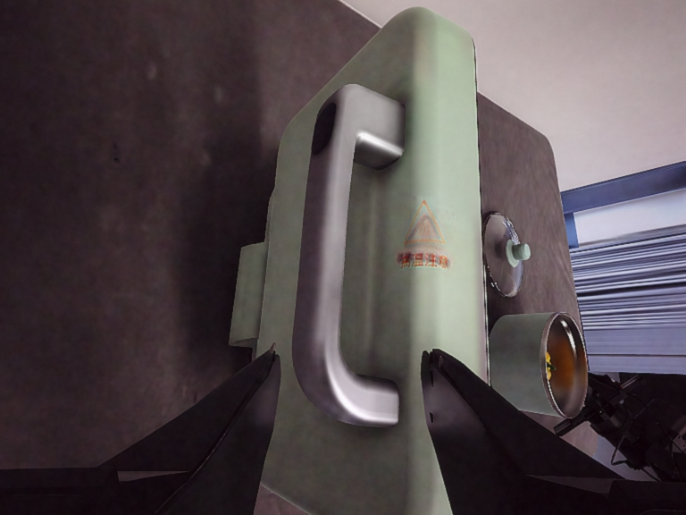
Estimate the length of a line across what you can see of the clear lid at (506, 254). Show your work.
Physical size ~ 15.4 cm
Opposite edges: (505, 216), (508, 297)
Apparent size = sqrt((508 - 505)**2 + (297 - 216)**2) = 81 px
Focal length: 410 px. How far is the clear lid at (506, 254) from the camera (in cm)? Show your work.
Distance from the camera = focal length * physical size / apparent size = 410 * 15.4 / 81 = 78.0 cm
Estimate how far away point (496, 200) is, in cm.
79.2
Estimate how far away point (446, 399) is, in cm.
9.8
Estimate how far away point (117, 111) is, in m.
0.325
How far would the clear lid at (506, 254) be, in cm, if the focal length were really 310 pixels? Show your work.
Distance from the camera = focal length * physical size / apparent size = 310 * 15.4 / 81 = 58.9 cm
